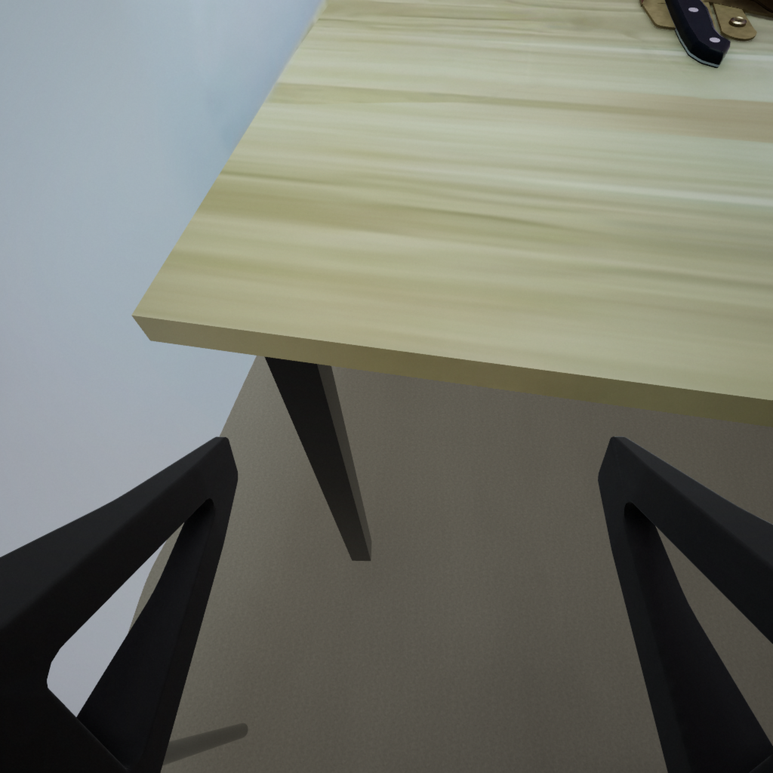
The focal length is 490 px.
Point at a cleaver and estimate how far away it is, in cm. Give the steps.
Location: (696, 41)
Opposite edges: (679, 42), (711, 20)
Span in the image = sqrt((711 - 679)^2 + (42 - 20)^2) = 39 px
Physical span: about 2.9 cm
Depth = focal length * physical span / span in the image = 490 * 2.9 / 39 = 36.4 cm
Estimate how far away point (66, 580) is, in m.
0.066
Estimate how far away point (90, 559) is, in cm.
7.0
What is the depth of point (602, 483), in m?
0.114
